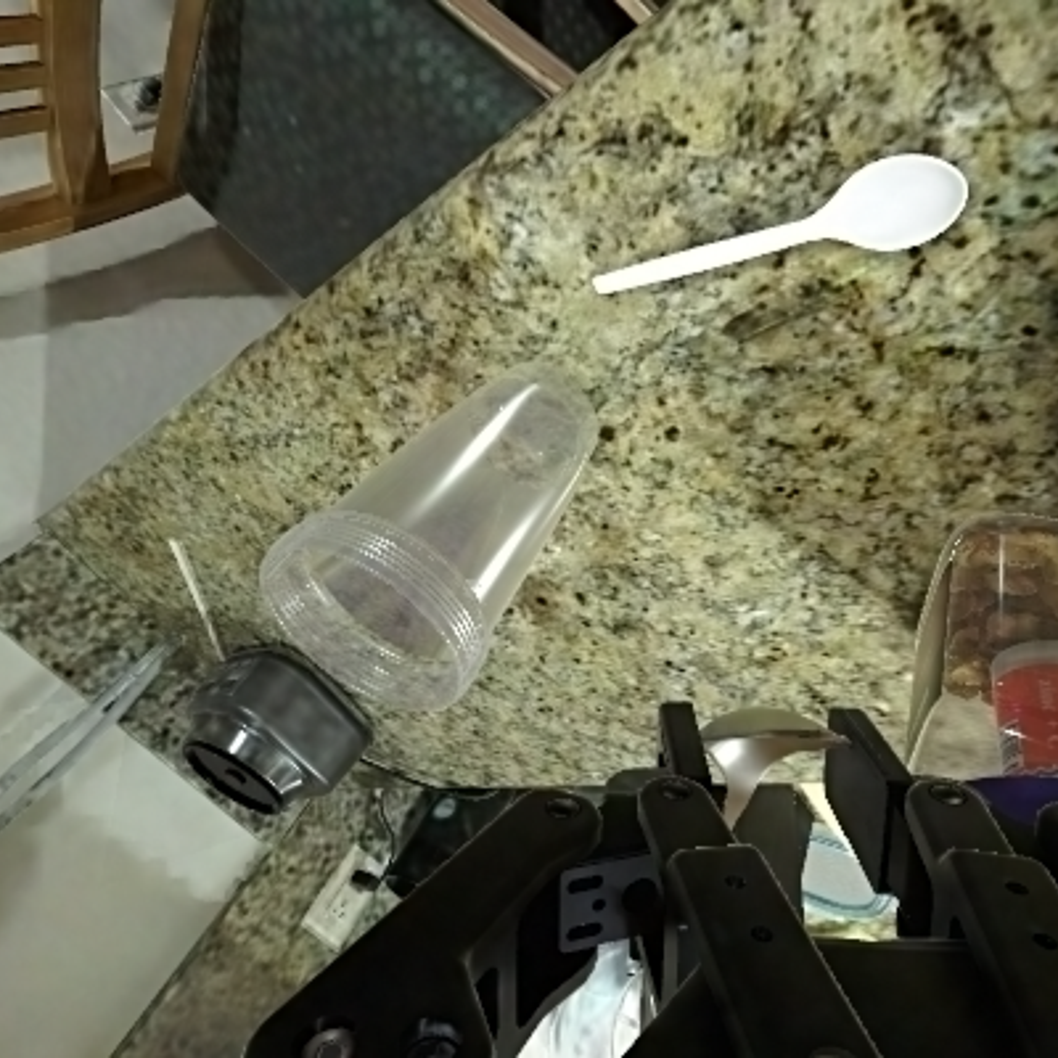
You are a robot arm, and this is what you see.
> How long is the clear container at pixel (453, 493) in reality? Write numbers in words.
One hundred eighty millimetres
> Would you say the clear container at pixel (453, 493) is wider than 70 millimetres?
Yep
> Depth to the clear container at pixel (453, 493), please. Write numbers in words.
Three hundred eighteen millimetres
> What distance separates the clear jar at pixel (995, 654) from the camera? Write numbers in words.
Two hundred ninety-nine millimetres
